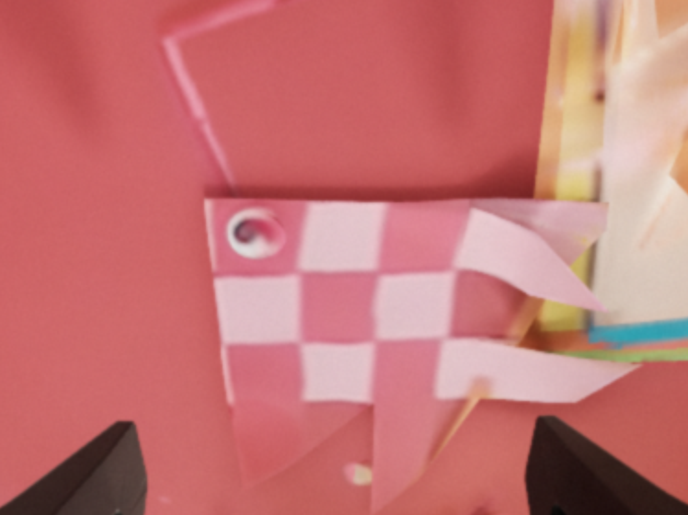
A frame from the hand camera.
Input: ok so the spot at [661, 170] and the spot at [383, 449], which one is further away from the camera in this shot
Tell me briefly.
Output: I'd go with the spot at [383, 449].
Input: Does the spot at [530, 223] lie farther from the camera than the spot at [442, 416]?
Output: nope
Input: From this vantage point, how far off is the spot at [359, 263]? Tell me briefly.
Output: I'd say 142 millimetres.
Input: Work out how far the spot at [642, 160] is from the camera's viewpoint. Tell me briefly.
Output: The depth is 130 millimetres.
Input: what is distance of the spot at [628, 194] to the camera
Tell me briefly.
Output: Approximately 133 millimetres.
